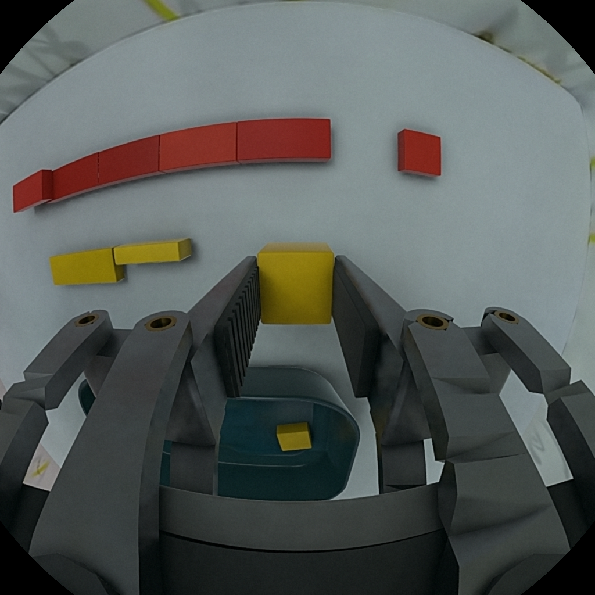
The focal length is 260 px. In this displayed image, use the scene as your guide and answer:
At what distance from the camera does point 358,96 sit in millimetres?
137

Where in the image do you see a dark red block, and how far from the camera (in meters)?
(130, 162), 0.136 meters

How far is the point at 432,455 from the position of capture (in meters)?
0.264

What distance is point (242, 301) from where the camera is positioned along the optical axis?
0.067 meters

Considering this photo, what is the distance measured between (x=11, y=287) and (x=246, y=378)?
1.089 ft

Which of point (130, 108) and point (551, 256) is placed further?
point (551, 256)

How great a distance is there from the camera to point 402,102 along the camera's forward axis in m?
0.137

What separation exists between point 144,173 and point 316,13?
7.14 inches

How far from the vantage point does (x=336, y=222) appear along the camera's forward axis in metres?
0.168

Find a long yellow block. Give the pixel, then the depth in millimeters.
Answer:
[97, 264], 160 millimeters

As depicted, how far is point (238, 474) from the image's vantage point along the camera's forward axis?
0.767ft

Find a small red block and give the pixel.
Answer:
[427, 153]

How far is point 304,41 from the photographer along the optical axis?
120 millimetres

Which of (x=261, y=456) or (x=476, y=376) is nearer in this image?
(x=476, y=376)

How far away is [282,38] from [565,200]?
12.36 inches

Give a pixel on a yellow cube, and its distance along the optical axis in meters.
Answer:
(284, 302), 0.099 meters

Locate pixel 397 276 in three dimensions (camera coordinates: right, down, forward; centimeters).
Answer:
(7.5, -1.5, 18.2)

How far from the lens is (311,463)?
0.792ft

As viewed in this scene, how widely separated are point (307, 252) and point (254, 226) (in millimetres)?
88

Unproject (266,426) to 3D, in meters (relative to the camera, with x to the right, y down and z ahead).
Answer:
(-0.030, 0.126, 0.228)

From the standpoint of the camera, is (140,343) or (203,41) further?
(203,41)
